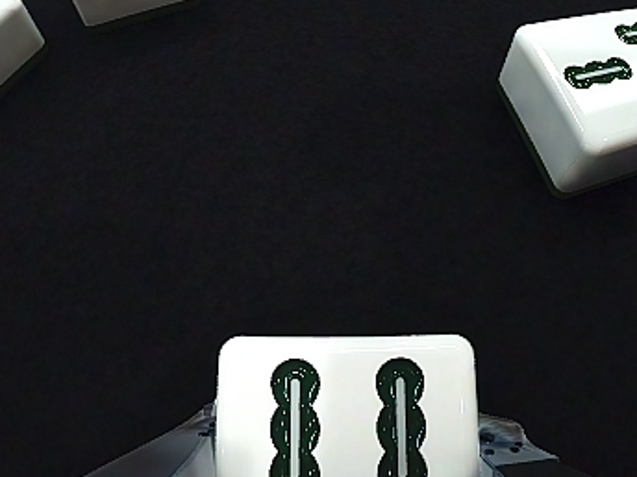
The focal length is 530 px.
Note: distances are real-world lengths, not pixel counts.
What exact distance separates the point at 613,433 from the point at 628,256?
0.038 m

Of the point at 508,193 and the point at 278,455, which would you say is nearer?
the point at 278,455

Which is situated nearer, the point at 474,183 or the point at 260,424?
the point at 260,424

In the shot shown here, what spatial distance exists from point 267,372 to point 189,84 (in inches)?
3.25

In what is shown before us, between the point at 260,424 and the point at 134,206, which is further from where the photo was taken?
the point at 134,206

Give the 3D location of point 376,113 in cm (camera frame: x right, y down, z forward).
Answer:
(1.3, -2.8, 11.7)

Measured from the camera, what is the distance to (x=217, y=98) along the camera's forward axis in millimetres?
120

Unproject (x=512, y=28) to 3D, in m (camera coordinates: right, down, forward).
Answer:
(0.051, -0.055, 0.126)

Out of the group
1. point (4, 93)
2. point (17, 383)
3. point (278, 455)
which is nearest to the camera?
point (278, 455)

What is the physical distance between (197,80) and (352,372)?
0.086 m

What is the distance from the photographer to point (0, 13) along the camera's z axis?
10.7 cm

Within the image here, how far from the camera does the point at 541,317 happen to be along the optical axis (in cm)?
9.8

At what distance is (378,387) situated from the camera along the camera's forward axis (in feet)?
0.210

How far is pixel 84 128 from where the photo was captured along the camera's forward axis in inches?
4.67

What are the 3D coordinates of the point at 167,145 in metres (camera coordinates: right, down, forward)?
(-0.034, -0.021, 0.116)

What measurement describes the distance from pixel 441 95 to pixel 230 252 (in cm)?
6.0

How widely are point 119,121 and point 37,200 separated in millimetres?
27

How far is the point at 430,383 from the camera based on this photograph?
64mm

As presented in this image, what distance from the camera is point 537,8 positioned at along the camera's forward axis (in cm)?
12.9

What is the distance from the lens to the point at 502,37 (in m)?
0.125

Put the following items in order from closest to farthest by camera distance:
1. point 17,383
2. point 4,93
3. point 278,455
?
point 278,455 → point 17,383 → point 4,93

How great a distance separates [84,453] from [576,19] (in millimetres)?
135

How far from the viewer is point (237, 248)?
106mm
